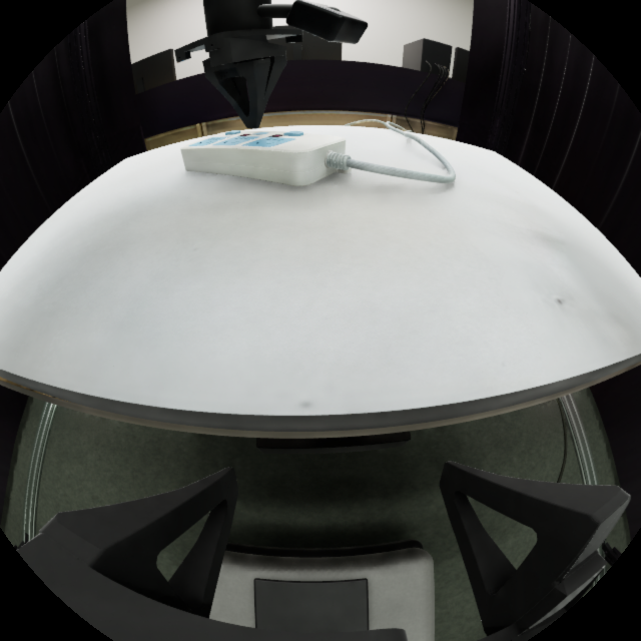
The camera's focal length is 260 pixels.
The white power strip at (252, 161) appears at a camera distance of 17 centimeters.
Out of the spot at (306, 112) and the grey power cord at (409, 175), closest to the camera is the grey power cord at (409, 175).
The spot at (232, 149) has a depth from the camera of 17 centimeters.
